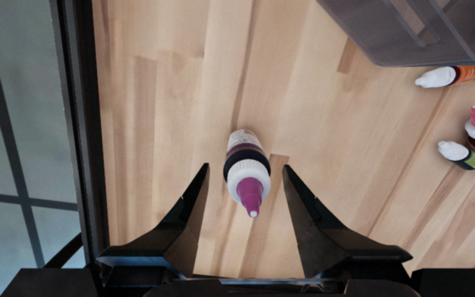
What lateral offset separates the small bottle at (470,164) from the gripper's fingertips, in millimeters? Right 250 millimeters.
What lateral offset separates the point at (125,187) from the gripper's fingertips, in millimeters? Left 145 millimeters.
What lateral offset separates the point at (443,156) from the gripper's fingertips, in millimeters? Right 240 millimeters.
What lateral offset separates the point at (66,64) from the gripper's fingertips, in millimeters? Left 157 millimeters.
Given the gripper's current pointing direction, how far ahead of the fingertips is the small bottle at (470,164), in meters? About 0.033 meters.
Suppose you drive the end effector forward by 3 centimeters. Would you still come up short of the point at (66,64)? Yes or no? Yes.
